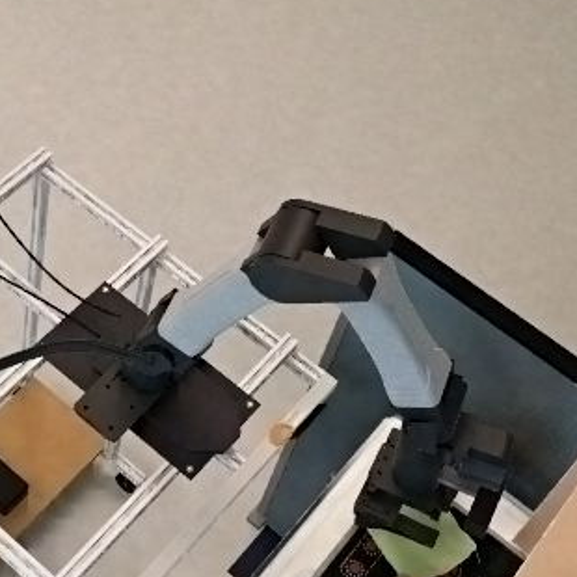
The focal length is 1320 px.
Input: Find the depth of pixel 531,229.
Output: 2.89 m
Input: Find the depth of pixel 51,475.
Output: 2.27 m
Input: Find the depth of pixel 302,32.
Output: 3.09 m
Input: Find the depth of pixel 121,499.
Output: 2.36 m
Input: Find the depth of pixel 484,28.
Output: 3.21 m
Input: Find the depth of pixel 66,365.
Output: 1.66 m
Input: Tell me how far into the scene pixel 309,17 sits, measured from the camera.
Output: 3.12 m
